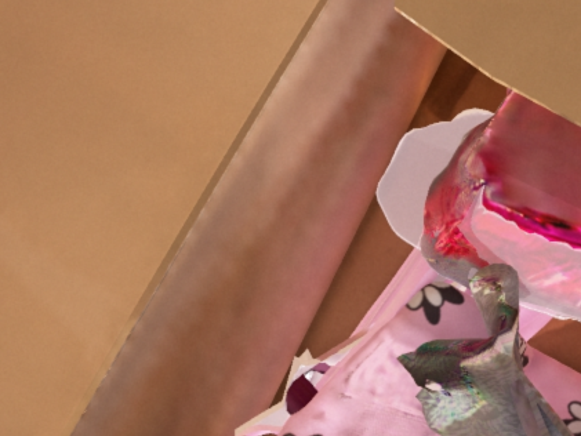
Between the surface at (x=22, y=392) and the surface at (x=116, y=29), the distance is 138 mm.
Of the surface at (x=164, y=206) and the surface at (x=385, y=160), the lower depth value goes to the surface at (x=164, y=206).
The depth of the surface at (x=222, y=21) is 548 mm.
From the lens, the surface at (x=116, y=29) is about 550 mm away.
